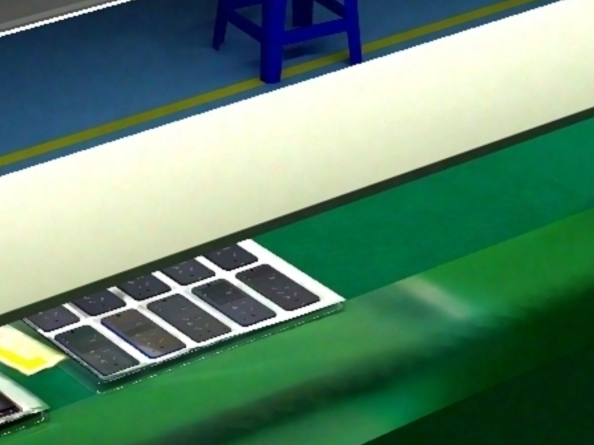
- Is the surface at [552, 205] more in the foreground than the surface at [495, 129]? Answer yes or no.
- no
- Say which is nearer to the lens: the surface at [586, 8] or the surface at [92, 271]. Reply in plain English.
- The surface at [92, 271] is closer.
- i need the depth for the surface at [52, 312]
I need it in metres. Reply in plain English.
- That's 4.41 metres.
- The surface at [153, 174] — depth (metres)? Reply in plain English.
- I'd estimate 3.88 metres.
